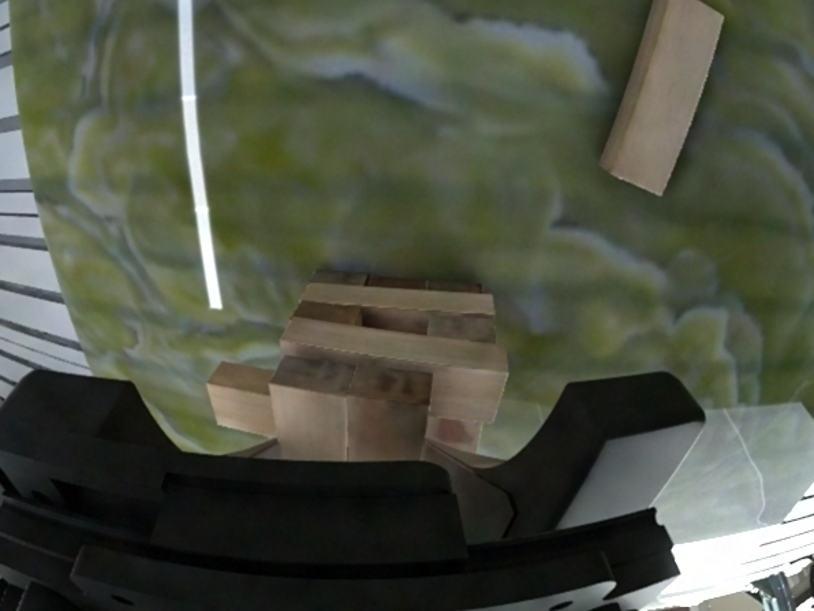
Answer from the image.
Would the gripper have to move left or right to meet the wooden block at [637, 137]?
=> right
So is point [138, 178] left of the fingers, or right of them?
=> left
Point [762, 23], relative to the gripper: left side or right side?
=> right
